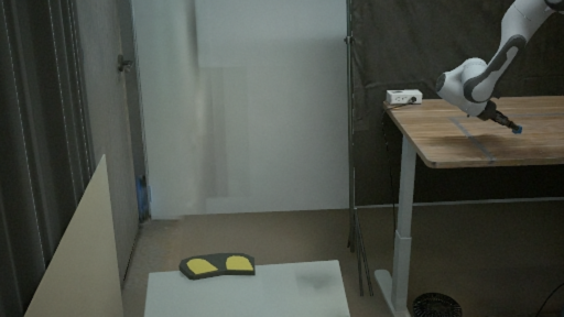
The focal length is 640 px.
- Compared with the dark grey yellow slab at <225, 260>, is point <336, 197> closer to the camera? (Y/N)
- N
- Compute the depth of point <550, 183> in camera coordinates. Tell me briefly.
- Looks like 301 centimetres.
- how far away is point <462, 258> from the camera in this shot
Answer in a sentence.
- It's roughly 324 centimetres from the lens.
- Between point <366, 172> and the dark grey yellow slab at <225, 260>, what's the distance? Tell me briefly.
- ~78 centimetres
- Would you say point <293, 194> is behind point <548, 263>, depth-wise, from the camera's view? (Y/N)
- Y
- What's the depth of point <533, 102> in this frame? Answer in a sentence.
- I'd say 275 centimetres.
- Camera distance of point <366, 172>? Answer in a sentence.
- The depth is 290 centimetres.
